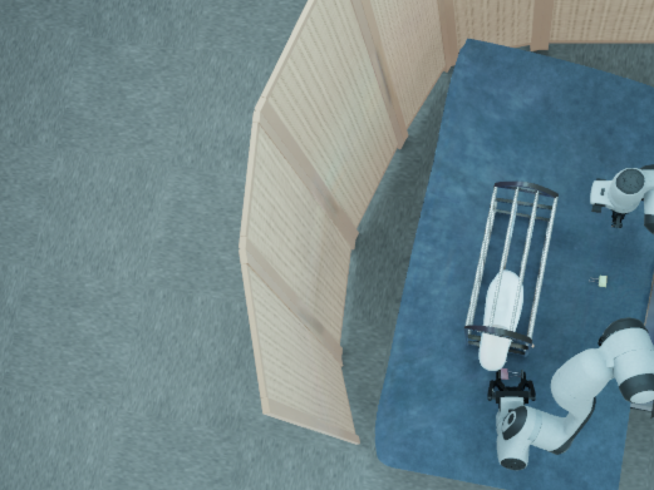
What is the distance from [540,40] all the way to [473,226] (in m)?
1.14

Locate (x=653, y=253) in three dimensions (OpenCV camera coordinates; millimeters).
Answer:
(979, 27, 3293)

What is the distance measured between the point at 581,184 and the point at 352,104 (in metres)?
0.75

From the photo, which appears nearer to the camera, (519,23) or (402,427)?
(402,427)

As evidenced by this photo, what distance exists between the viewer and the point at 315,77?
2.88m

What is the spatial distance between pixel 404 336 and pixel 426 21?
1.08m

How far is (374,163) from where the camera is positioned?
13.089 ft

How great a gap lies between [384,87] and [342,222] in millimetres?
536

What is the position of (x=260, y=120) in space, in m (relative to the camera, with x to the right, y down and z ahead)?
(-0.157, -0.293, 2.580)

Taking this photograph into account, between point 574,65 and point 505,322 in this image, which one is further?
point 574,65

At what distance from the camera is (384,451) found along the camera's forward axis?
10.811 ft

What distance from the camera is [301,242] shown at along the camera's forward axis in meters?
3.22

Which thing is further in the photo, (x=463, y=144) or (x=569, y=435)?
(x=463, y=144)

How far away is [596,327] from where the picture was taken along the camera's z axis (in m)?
3.27

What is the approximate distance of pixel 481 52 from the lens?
3.50 meters

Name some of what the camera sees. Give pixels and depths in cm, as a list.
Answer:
- folding screen (309, 183): 323.6 cm
- shoe rack (511, 336): 290.3 cm

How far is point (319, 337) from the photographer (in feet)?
11.75

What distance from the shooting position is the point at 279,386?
263.1cm
